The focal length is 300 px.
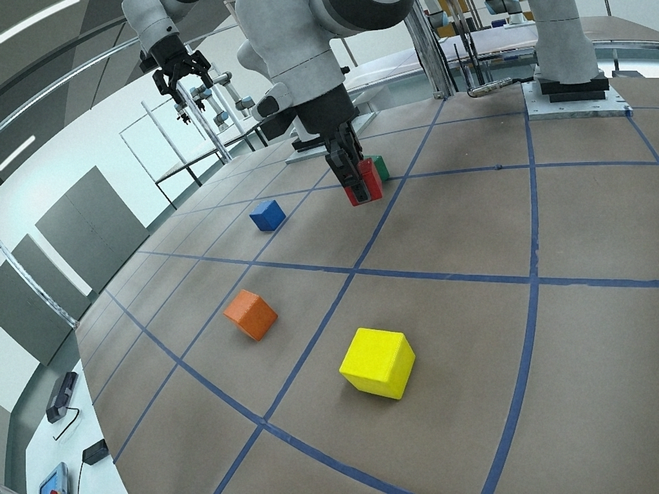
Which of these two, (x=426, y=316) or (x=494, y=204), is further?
(x=494, y=204)

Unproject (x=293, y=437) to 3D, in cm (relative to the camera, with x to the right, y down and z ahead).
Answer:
(-3.8, 20.0, 27.0)

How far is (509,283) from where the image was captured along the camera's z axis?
0.29 meters

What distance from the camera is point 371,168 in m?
0.42

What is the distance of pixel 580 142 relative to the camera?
37.4 centimetres

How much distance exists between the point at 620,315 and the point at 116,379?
85.1cm

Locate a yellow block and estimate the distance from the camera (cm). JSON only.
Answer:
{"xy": [379, 369], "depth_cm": 23.8}

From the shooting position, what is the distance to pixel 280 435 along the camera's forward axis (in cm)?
27.8

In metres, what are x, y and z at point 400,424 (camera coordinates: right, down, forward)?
(0.065, 0.163, 0.235)

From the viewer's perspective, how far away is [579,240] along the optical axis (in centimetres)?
26.7

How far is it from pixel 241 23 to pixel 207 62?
401 millimetres

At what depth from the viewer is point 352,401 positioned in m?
0.28

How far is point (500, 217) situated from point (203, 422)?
0.49m

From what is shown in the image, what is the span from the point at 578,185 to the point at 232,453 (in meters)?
0.58

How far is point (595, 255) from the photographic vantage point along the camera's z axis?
0.24 meters

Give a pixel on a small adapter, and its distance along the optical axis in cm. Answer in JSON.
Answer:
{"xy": [96, 453], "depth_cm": 42.3}

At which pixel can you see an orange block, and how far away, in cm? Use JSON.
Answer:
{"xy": [247, 321], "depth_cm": 38.7}

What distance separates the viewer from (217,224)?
2.845 ft

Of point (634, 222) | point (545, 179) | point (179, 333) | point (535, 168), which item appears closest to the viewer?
point (634, 222)

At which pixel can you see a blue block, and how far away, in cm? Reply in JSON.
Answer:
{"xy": [262, 217], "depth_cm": 61.8}
